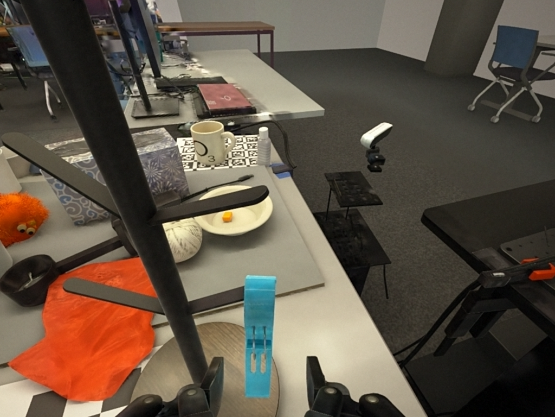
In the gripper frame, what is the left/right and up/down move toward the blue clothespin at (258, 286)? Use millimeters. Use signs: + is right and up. -7, +50
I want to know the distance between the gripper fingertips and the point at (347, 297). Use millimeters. 289
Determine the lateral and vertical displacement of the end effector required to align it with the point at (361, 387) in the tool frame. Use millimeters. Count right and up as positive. +111, -105
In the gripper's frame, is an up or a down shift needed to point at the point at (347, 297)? down
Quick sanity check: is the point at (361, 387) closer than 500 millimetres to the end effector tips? yes
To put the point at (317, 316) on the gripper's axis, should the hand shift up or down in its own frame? down
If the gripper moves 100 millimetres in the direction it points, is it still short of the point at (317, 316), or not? yes
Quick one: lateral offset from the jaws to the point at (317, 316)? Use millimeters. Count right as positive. +68
